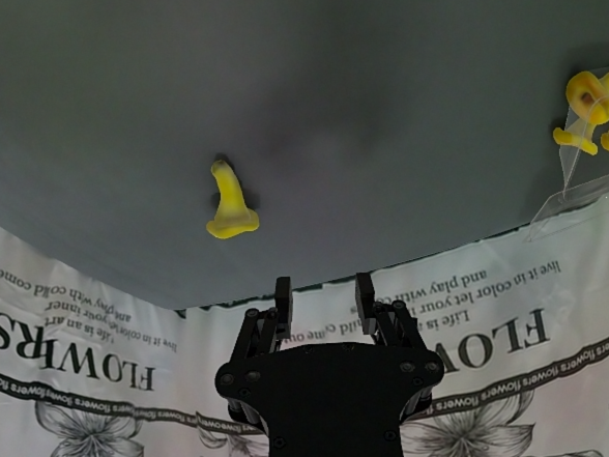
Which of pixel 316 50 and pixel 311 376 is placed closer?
pixel 311 376

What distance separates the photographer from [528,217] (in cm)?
30.7

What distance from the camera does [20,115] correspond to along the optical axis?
136mm

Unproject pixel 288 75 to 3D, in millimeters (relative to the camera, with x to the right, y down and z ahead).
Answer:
(-8, -81, 150)

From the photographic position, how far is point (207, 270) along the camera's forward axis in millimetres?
348

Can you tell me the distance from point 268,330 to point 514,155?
0.764ft

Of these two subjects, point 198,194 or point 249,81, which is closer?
point 249,81

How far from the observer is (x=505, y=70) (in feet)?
0.481

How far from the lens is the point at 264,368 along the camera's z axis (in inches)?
4.48

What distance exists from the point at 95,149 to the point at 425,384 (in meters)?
0.232

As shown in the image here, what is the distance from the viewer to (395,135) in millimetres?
193

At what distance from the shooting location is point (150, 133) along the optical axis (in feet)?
0.565

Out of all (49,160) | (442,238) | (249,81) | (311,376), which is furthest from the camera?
(442,238)

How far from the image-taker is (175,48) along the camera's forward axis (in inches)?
5.02

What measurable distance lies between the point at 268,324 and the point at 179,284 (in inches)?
11.12

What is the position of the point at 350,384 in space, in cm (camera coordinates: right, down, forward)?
(1.7, 5.8, 10.5)

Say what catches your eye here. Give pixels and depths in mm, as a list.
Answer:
- yellow mushroom [229, 221]: 217 mm
- clear plastic box [599, 180]: 187 mm
